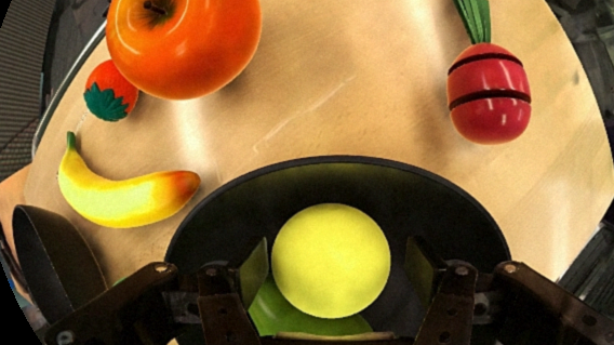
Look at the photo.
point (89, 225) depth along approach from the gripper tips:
0.8in
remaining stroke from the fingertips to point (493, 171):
0.9in
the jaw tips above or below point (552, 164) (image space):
below
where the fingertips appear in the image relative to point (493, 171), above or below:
below
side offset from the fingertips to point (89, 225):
9.6in to the left
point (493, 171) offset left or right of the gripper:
4.3in to the right
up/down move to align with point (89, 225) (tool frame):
0.9in down
